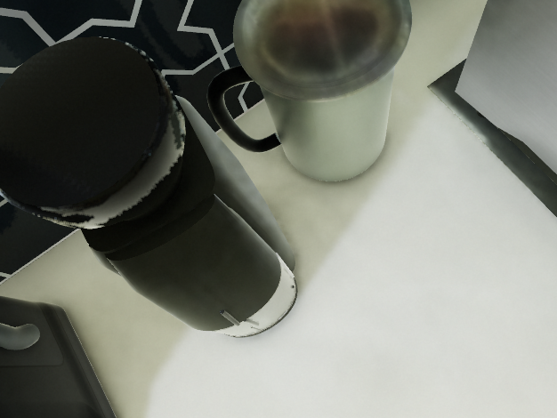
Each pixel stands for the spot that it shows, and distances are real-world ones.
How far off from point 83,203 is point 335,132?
23.5cm

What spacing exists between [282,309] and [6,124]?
281 mm

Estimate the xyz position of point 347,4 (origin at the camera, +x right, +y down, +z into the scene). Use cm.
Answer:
(5.1, -15.2, 34.3)

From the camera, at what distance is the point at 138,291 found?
285 millimetres

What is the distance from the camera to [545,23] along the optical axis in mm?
318

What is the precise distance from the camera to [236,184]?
29.2cm

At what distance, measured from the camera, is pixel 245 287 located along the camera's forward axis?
32.2cm

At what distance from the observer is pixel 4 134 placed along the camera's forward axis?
21.6 cm

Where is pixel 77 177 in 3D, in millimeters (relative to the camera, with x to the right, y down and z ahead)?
(-88, -14, 202)

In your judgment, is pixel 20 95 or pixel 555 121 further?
pixel 555 121

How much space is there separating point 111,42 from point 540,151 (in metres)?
0.367

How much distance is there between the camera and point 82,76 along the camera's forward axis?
218mm

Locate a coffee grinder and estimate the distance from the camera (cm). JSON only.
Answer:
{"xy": [185, 200], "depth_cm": 26.6}

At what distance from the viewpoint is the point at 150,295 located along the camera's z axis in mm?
286

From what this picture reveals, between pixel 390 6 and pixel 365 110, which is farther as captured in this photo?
pixel 365 110

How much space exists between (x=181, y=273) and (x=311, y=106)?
0.516 ft

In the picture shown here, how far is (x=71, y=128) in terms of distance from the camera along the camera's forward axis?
209mm

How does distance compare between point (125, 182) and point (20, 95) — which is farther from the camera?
point (20, 95)
